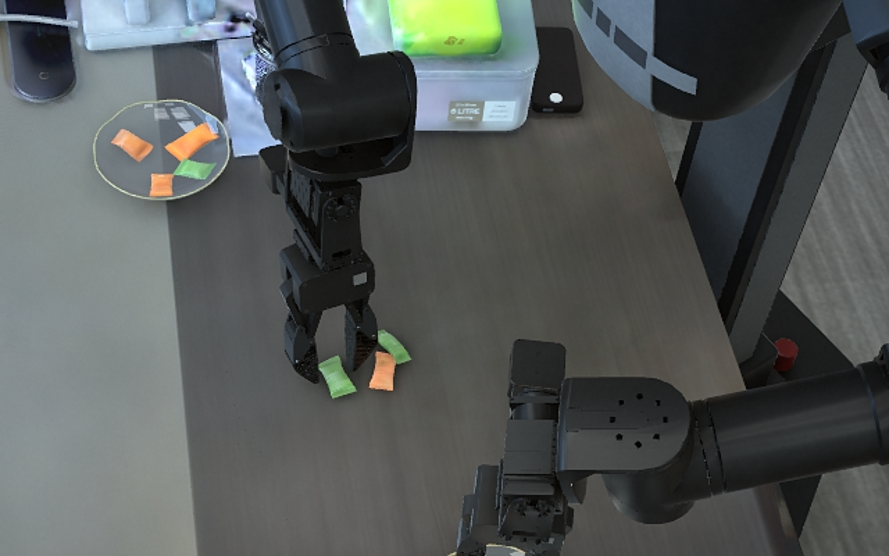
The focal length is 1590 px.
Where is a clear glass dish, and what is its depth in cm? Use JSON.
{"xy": [156, 121], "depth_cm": 187.1}
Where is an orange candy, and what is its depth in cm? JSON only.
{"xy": [178, 146], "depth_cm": 185.0}
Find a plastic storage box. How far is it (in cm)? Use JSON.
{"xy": [492, 109], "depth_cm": 188.2}
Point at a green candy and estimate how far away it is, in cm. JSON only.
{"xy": [331, 373], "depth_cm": 167.1}
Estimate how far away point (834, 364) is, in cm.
231.2
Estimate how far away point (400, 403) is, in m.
1.667
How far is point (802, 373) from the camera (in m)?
2.298
